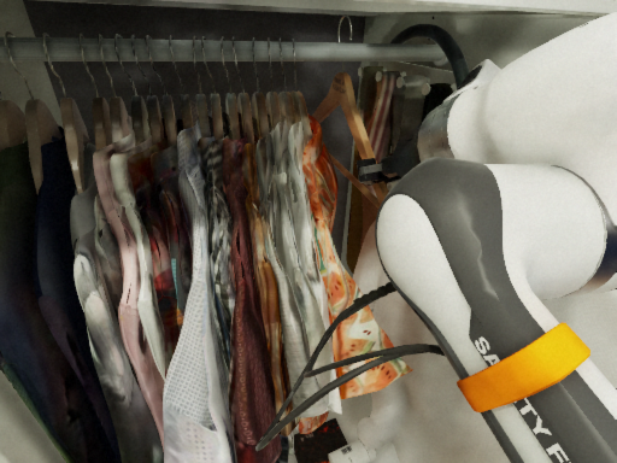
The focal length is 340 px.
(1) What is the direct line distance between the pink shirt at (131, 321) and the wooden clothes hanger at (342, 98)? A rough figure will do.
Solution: Around 45 centimeters.
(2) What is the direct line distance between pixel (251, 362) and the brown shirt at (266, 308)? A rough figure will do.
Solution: Around 6 centimeters.
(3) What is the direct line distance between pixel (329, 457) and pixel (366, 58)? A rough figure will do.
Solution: Around 90 centimeters.
